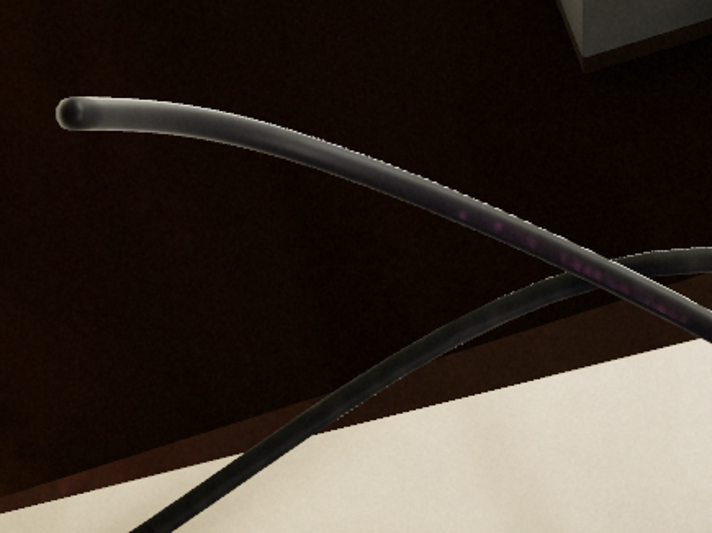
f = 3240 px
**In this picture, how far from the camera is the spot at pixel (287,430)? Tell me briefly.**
About 805 millimetres.

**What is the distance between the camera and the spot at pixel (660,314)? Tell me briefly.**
772 millimetres from the camera.

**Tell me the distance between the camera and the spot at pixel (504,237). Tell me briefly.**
Roughly 776 millimetres from the viewpoint.

